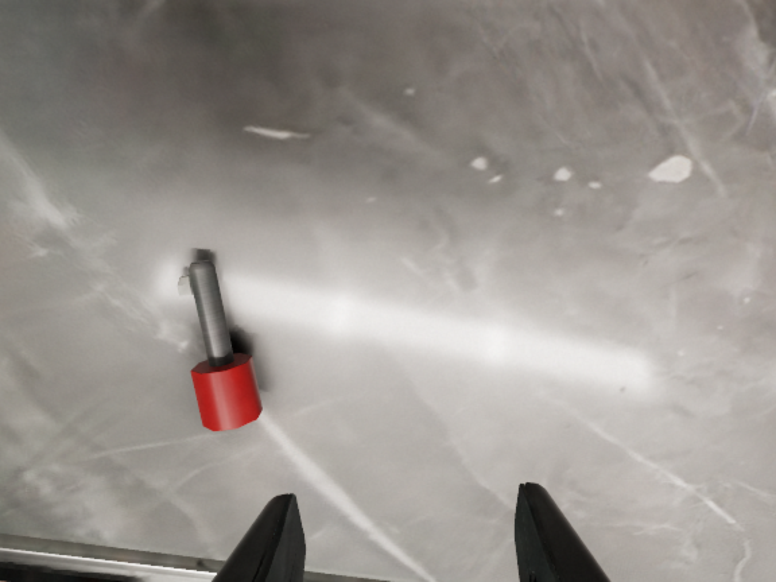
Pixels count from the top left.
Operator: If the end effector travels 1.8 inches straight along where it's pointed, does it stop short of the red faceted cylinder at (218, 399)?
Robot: yes
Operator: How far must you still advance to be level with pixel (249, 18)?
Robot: Pixel (249, 18): 0.117 metres.
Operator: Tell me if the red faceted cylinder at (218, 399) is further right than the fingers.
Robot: no
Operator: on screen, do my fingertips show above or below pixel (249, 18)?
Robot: In the 2D image, the fingertips are below pixel (249, 18).
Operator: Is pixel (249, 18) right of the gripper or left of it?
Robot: For pixel (249, 18), it's left.
